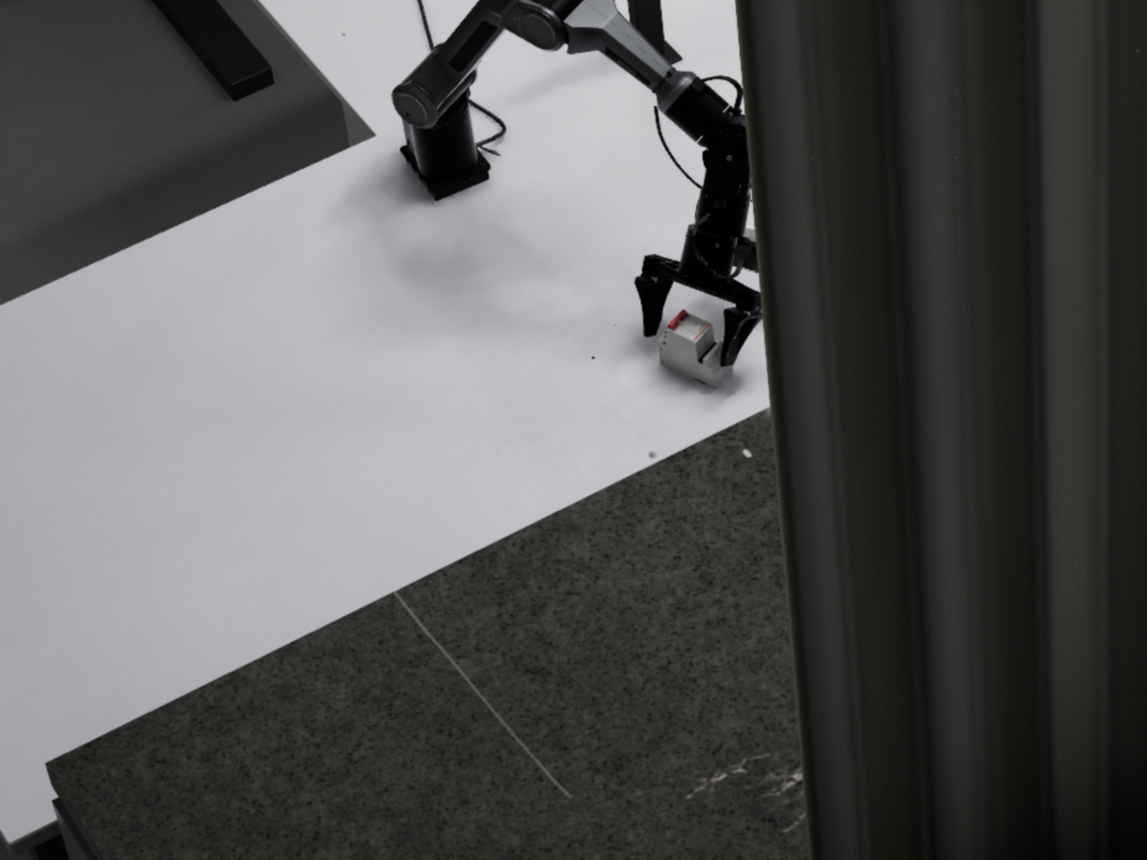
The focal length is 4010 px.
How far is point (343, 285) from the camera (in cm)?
468.1
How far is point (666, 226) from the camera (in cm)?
470.7
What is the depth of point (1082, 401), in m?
3.511
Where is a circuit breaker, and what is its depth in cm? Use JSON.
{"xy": [700, 360], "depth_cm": 449.5}
